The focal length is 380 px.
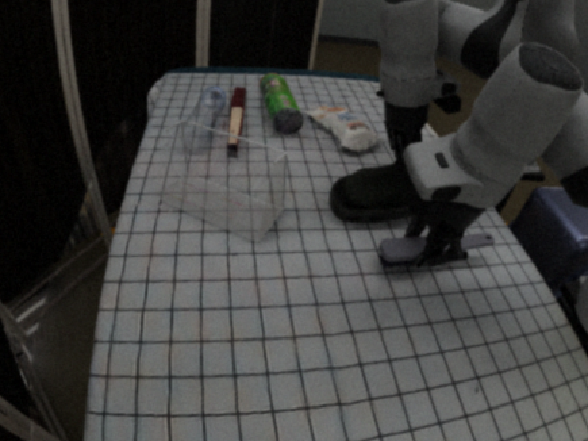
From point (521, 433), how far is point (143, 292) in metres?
0.528

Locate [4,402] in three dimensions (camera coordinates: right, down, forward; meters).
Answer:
(-0.625, 0.372, 0.579)

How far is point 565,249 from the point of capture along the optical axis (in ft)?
2.161

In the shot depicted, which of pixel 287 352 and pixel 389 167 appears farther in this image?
pixel 389 167

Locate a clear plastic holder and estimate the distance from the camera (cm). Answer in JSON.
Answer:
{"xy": [212, 158], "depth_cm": 56.0}

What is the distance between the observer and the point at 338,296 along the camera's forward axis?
20.07 inches

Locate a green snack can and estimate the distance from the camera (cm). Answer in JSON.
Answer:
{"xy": [272, 98], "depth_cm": 81.4}

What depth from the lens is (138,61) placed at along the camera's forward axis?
1.148 m

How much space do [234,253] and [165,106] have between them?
0.511 m

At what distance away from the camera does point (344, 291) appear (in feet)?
1.698

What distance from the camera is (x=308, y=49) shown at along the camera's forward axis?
1618 millimetres

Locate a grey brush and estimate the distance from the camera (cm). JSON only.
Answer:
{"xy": [403, 256], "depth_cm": 52.0}

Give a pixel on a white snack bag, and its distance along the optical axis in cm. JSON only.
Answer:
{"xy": [353, 129], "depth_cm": 79.5}

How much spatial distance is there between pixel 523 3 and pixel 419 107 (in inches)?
9.28

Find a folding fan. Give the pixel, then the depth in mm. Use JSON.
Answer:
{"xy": [237, 129], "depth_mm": 762}

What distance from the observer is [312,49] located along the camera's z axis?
1.621 metres

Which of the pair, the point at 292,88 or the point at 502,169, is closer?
the point at 502,169

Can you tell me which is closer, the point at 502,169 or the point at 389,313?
the point at 502,169

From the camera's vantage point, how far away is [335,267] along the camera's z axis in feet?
1.802

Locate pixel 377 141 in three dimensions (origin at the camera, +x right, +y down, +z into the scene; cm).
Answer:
(18.2, -17.4, 80.6)

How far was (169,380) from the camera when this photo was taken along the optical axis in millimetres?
395

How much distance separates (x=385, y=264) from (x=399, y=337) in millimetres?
114
